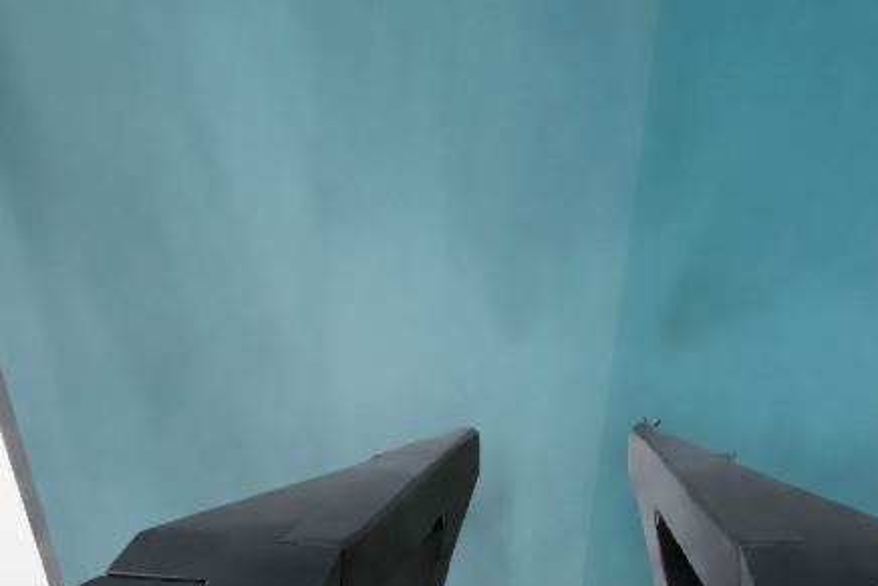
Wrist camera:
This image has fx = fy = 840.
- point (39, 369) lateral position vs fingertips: 12 centimetres left
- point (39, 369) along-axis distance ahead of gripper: 3 centimetres
